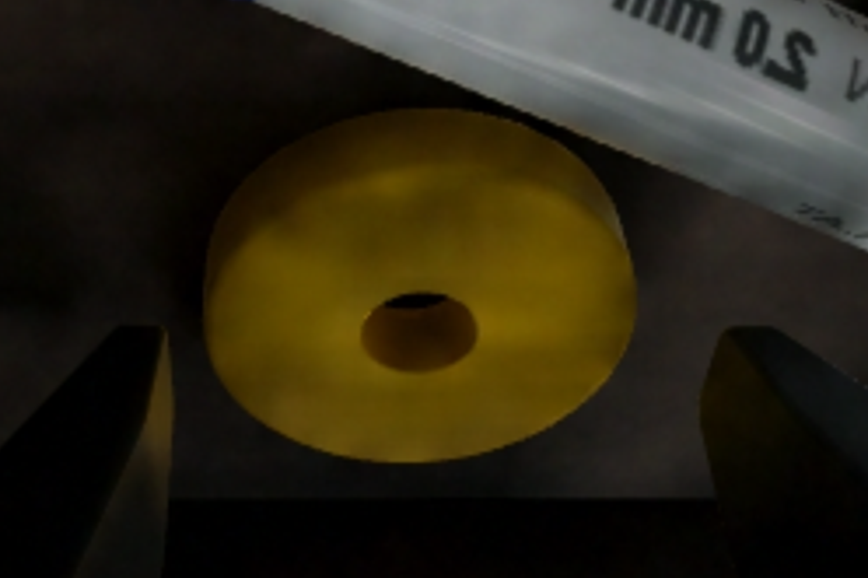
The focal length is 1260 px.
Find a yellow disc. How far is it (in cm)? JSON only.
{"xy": [365, 183], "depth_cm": 9.4}
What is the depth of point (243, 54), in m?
0.095
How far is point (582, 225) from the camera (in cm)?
9.7
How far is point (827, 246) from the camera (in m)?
0.109
